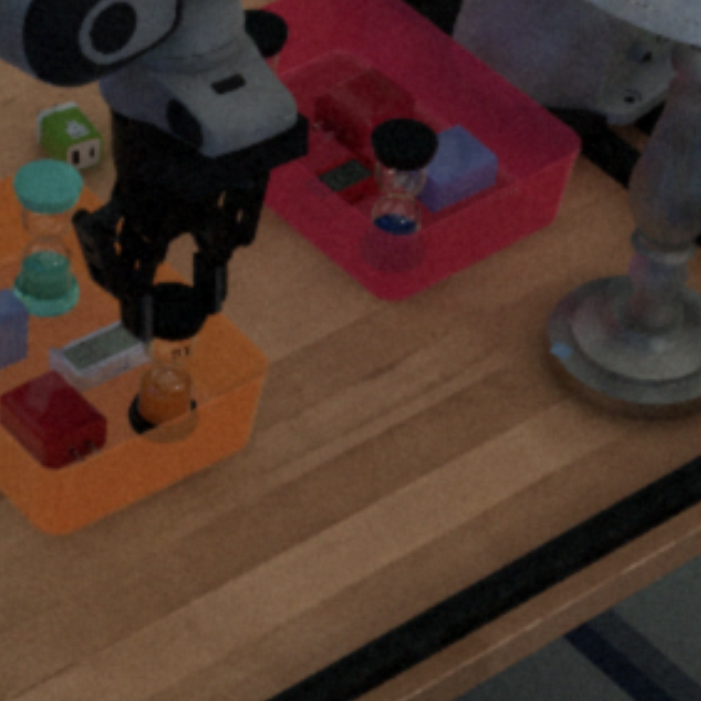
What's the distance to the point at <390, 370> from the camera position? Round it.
Roughly 8 feet
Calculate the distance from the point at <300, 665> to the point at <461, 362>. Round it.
Roughly 1 foot
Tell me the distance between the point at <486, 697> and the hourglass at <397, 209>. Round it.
Roughly 3 feet
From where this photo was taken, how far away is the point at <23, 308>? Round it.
Roughly 7 feet
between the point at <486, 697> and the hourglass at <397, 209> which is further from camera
The point at <486, 697>
